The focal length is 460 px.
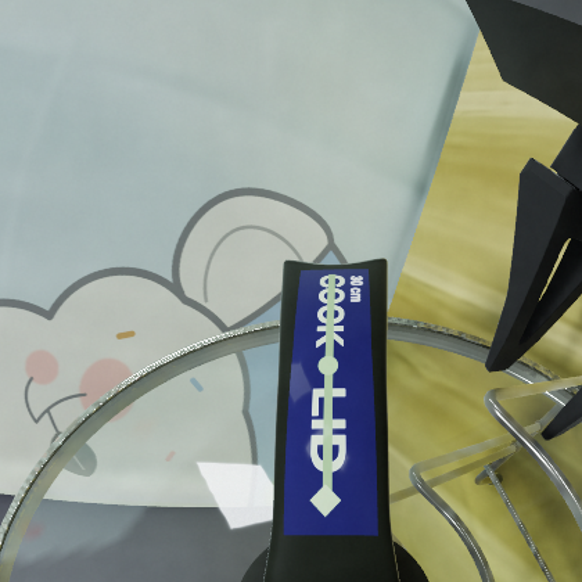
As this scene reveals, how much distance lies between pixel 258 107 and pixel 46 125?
14.6cm

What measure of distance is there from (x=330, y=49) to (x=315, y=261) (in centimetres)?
16.6

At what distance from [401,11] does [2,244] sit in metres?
0.351

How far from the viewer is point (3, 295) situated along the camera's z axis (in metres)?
0.277

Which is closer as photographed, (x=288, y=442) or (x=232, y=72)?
(x=288, y=442)

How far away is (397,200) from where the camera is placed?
0.374 m

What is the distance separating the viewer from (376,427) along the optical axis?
116 mm

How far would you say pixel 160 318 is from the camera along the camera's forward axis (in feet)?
1.068

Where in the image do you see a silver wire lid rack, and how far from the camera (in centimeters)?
(548, 469), 11.6 centimeters

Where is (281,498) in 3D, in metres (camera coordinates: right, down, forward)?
(-0.003, 0.053, 0.108)

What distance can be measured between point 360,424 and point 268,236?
9.33 inches

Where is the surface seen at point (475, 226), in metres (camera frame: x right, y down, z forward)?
(0.138, -0.050, 0.321)

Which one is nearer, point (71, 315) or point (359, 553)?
point (359, 553)

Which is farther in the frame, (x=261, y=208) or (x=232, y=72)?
(x=261, y=208)

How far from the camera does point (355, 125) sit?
13.38 inches

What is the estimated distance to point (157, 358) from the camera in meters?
0.333

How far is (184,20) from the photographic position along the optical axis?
267mm

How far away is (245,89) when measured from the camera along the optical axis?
299 millimetres
